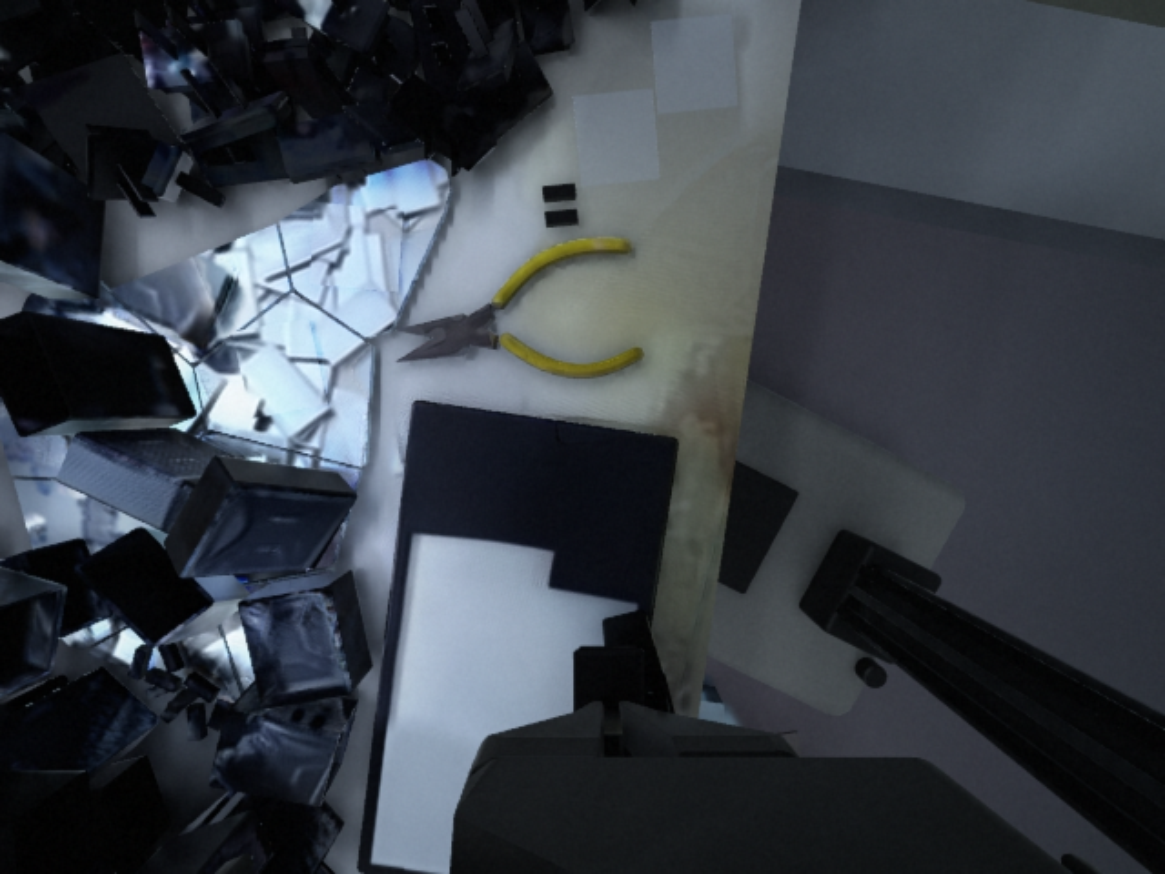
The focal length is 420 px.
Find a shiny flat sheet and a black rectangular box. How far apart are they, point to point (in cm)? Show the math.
Shiny flat sheet: at (352, 235), depth ≈ 19.9 cm
Black rectangular box: at (148, 386), depth ≈ 18.6 cm
Difference in the image plane ≈ 11.1 cm
Depth difference = 19.9 − 18.6 = 1.3 cm
Straight-line distance = √(difference in the image plane² + depth difference²) = √(11.1² + 1.3²) = 11.2 cm
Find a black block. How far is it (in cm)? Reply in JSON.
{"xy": [317, 81], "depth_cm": 17.5}
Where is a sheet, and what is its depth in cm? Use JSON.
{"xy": [408, 188], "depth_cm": 20.0}
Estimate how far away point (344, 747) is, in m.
0.22
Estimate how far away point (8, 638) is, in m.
0.19
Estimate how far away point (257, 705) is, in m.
0.20
